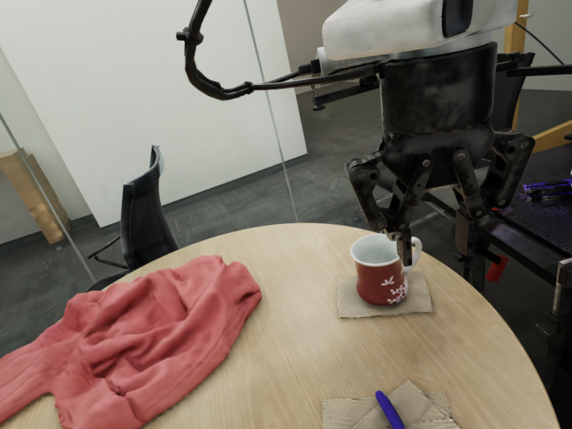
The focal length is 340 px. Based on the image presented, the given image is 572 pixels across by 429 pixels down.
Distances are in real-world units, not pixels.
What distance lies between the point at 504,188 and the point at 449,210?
0.488 m

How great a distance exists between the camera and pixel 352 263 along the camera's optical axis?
72.1 cm

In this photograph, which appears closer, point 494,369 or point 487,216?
point 487,216

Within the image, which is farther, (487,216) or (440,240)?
(440,240)

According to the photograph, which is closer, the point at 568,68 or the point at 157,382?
the point at 157,382

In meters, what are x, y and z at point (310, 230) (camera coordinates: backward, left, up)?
(-0.878, -0.065, -0.042)

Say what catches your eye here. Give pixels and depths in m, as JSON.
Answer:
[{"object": "coral red cloth", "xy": [121, 356], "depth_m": 0.587}, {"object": "cup", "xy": [387, 287], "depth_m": 0.566}, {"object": "chair", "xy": [148, 238], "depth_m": 1.067}]

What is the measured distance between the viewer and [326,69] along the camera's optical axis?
288 millimetres

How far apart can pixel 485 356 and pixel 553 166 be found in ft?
1.760

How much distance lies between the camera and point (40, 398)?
592mm

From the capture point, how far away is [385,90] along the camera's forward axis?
0.234 m

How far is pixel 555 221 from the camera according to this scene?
0.572m

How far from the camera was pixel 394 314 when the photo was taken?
57.2cm

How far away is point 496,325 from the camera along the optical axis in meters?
0.510

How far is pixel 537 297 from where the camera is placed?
140.0 centimetres

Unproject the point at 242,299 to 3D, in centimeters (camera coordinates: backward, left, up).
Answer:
(-64.2, 8.2, -16.2)

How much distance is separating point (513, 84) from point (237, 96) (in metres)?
1.519

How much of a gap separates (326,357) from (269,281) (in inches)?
9.35
